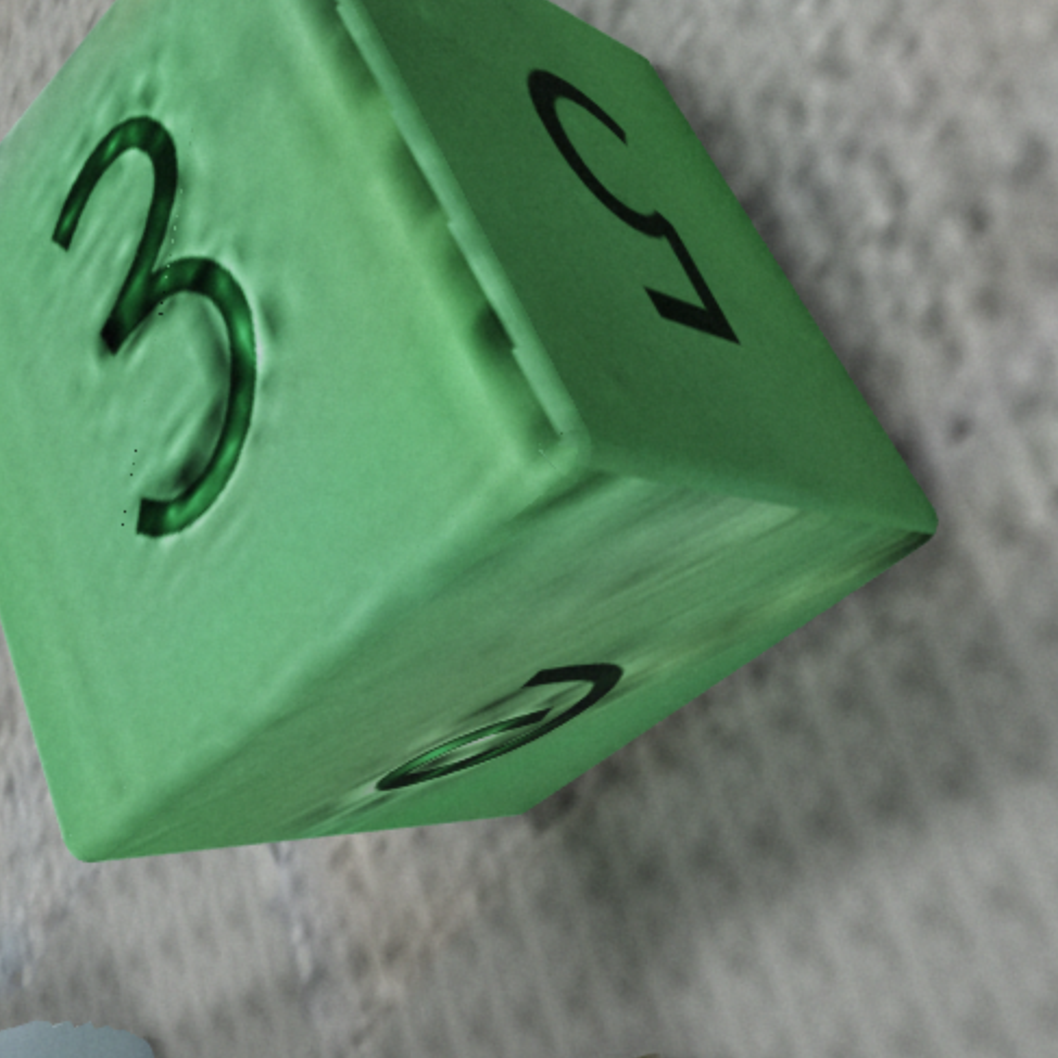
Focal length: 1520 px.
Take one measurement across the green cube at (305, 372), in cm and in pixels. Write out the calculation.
Real span ≈ 9.6 cm
Edge pixels: (89, 34), (568, 783)
Span in the image = √((568 − 89)² + (783 − 34)²) = 889 px
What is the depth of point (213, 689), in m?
0.128
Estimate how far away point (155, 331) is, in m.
0.139
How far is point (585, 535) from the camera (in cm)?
11.9
